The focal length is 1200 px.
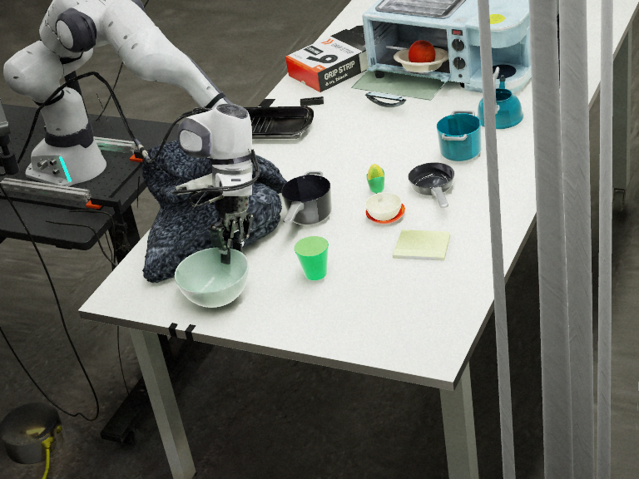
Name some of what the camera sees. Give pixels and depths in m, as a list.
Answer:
- teal pot [461, 144]: 2.985 m
- black saucepan [309, 204]: 2.836 m
- pale green bowl [204, 285]: 2.729 m
- green cup [315, 261]: 2.659 m
- black baking tray [266, 129]: 3.287 m

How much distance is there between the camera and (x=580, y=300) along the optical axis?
157.1 cm

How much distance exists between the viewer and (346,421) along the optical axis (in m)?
3.414

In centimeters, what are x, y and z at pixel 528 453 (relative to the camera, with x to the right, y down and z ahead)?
(56.2, 57.6, 321.9)

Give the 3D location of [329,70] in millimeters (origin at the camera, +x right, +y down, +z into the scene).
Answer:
(27, -481, 3407)

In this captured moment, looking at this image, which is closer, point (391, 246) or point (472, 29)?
point (391, 246)

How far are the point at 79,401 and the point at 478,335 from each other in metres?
1.590

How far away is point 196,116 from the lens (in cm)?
263.4

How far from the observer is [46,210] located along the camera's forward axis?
10.293 feet

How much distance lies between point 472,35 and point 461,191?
51.8 centimetres

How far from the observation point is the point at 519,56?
10.796 ft

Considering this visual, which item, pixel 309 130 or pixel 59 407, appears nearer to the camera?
pixel 309 130

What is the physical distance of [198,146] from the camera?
2617 millimetres

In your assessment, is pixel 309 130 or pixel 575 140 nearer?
pixel 575 140

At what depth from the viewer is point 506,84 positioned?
324.0 centimetres

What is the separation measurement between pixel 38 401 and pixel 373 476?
3.634ft

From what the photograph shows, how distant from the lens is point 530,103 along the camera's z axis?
3214 mm

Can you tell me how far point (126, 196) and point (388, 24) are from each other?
0.931 metres
